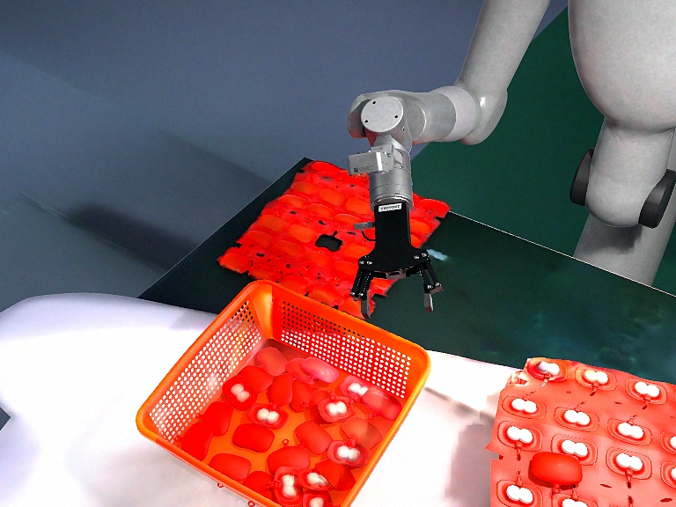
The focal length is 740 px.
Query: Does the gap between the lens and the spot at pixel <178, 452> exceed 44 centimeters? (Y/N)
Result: Y
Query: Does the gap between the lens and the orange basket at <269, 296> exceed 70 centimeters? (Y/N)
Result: Y
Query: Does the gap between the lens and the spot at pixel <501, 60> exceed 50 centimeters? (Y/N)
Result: Y
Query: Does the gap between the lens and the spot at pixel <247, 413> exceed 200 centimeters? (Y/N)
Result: N
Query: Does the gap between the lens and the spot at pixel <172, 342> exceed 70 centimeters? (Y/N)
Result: Y
